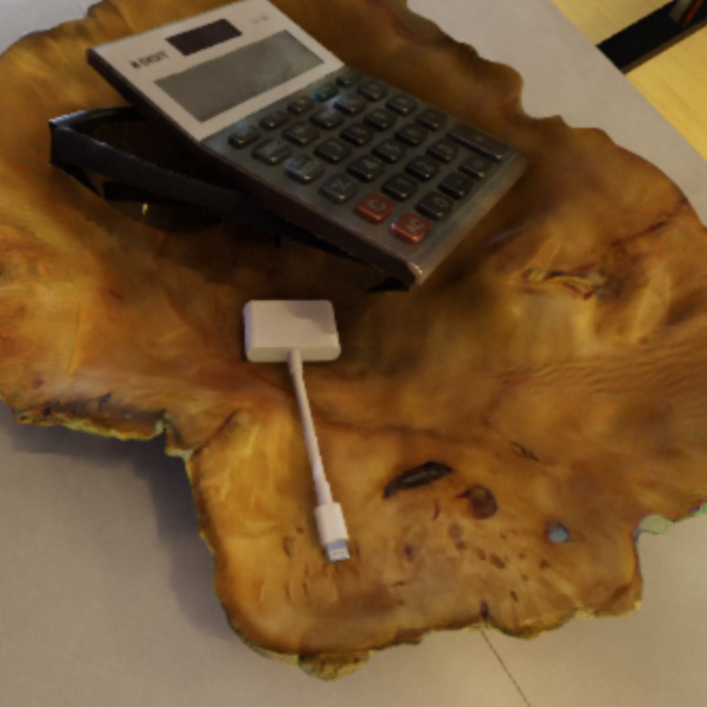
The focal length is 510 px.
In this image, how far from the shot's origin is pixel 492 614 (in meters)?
0.135

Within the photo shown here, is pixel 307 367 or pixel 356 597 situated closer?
pixel 356 597

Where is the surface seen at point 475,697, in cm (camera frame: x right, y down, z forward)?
(4.5, 13.0, 17.1)

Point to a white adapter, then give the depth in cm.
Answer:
(309,326), 21.5 cm

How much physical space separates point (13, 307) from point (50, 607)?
113mm

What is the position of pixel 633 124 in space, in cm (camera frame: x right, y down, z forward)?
(12.9, -9.7, 32.1)

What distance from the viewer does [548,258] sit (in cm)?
23.1

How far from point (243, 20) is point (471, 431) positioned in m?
0.192

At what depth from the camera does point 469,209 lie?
0.204 m

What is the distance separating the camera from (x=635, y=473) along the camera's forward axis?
17.8cm

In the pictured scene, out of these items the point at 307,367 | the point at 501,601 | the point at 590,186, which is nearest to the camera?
the point at 501,601

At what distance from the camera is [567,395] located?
0.209 m

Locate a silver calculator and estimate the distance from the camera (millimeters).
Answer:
[339,165], 202 millimeters

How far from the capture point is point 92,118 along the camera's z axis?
20.0 cm

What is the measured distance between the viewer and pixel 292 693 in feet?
0.525

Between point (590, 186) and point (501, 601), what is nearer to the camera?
point (501, 601)

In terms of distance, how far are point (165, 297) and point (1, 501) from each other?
10.9 cm

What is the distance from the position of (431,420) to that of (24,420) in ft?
0.478

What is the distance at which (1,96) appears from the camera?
21.2cm
